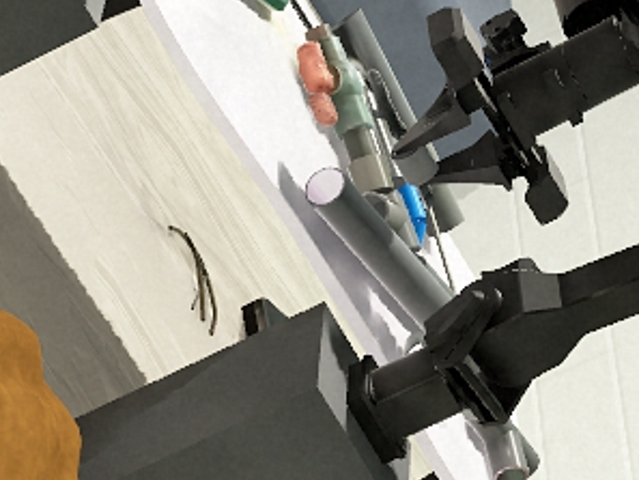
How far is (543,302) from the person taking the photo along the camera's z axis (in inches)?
111.78

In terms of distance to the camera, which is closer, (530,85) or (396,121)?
(530,85)

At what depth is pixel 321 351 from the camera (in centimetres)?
285.8

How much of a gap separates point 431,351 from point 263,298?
90.5 centimetres

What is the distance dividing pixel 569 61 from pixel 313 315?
0.937ft

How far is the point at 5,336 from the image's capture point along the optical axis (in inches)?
108.13

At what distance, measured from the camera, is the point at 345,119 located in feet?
10.364

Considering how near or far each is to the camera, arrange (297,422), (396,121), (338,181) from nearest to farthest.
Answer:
(297,422) < (338,181) < (396,121)

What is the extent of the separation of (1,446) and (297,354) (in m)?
0.292

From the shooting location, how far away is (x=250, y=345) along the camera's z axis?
9.616ft

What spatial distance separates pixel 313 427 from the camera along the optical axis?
2.820m

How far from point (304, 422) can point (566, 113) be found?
0.354 metres

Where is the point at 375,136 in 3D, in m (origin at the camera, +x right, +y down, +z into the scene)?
(0.047, -0.086, 3.194)

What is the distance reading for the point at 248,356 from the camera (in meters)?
2.916

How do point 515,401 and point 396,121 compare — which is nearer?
point 515,401

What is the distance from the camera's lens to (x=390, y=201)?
122.72 inches

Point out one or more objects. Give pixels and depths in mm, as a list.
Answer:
- long grey pipe (345,207): 3001 mm
- thin dark strands (201,278): 3648 mm

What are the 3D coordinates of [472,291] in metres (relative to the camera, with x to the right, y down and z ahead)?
(0.114, 0.038, 2.856)
